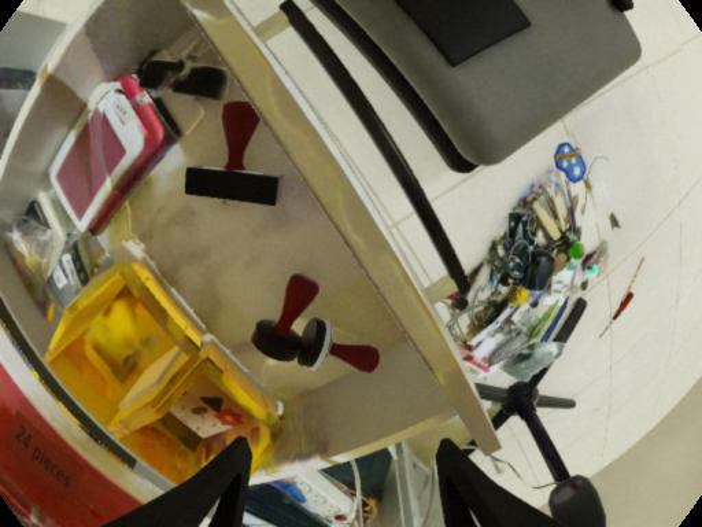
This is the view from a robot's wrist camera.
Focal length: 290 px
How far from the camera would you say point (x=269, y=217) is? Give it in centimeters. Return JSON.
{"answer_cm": 22.5}
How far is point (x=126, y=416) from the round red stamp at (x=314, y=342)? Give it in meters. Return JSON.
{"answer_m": 0.195}
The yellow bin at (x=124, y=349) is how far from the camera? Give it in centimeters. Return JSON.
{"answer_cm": 26.8}
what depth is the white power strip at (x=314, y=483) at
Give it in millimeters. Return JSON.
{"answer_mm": 403}
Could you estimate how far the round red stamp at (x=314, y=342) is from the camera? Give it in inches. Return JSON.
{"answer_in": 8.6}
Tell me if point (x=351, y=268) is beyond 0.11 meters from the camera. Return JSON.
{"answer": true}
